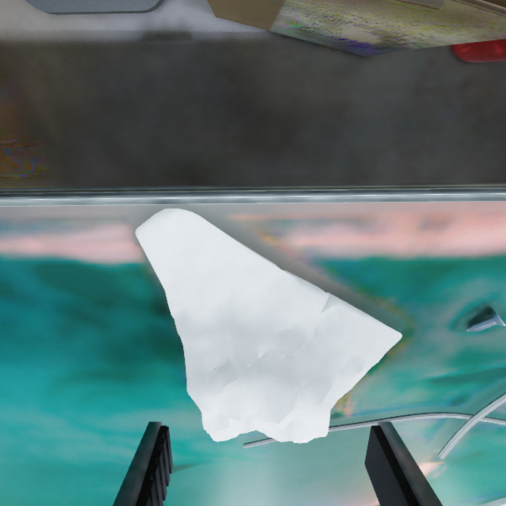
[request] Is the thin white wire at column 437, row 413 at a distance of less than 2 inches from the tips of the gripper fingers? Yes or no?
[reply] No.
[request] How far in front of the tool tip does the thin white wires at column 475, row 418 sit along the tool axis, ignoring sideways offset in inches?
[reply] 0.6 inches.
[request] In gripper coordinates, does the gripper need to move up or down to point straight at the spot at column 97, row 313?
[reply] Up.
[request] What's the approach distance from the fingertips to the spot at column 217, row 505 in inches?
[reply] 1.8 inches.
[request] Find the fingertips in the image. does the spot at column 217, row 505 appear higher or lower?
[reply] Lower.
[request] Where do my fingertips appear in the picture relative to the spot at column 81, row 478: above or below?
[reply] Above.
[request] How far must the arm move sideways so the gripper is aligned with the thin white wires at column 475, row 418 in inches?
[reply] Right: 4.0 inches.
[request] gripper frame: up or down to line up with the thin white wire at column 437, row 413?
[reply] Down.
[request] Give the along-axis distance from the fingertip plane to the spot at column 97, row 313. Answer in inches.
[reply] 0.3 inches.
